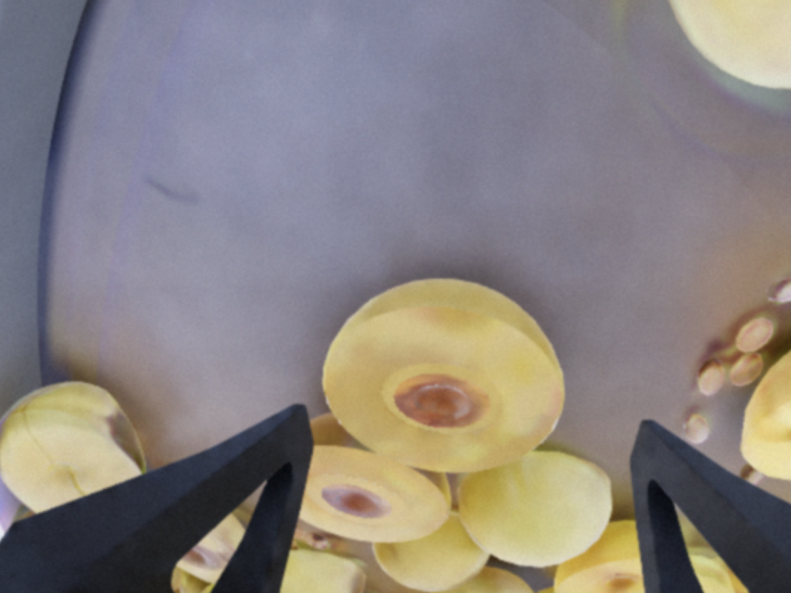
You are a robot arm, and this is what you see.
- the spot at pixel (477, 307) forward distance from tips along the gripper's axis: 0.009 m
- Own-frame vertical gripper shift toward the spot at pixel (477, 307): up
